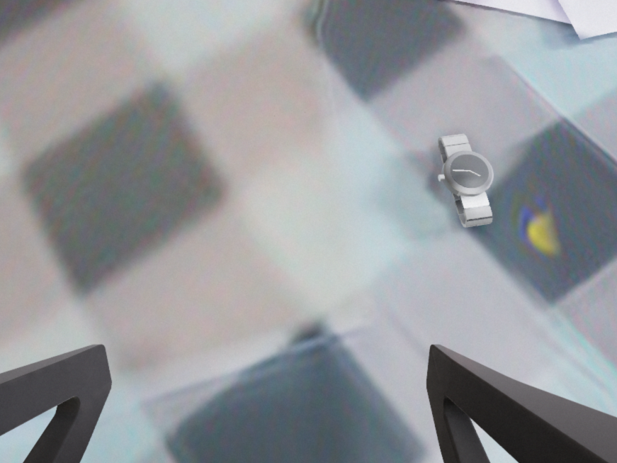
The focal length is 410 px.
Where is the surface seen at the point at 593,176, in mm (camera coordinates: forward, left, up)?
(275, -194, 37)

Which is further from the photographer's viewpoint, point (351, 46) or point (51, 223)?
point (351, 46)

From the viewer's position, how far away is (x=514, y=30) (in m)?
0.31

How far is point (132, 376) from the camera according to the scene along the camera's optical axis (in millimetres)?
237

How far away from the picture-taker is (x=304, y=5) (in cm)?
32.8

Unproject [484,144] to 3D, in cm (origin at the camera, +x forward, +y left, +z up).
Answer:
(28.6, -12.4, 6.1)

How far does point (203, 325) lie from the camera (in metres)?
0.25

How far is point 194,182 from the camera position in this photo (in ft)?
0.91

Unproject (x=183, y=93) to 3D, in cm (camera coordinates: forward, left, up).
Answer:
(30.0, 9.1, 10.0)

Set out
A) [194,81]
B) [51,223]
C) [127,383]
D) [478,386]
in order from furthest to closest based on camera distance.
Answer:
[194,81]
[51,223]
[127,383]
[478,386]

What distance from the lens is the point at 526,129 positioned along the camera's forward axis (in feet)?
0.95

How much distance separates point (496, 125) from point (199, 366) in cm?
25.6

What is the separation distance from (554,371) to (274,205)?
0.20 metres

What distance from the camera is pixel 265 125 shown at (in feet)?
0.96

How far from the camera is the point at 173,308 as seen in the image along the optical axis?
0.820 feet

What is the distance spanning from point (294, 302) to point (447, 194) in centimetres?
12.6

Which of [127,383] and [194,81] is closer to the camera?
[127,383]

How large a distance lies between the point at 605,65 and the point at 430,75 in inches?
5.26

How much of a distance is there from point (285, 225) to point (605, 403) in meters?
0.21

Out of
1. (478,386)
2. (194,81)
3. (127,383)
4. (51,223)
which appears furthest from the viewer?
(194,81)

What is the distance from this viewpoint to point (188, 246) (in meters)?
0.26

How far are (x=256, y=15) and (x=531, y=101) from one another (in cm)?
21.9

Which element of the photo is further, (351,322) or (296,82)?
(296,82)
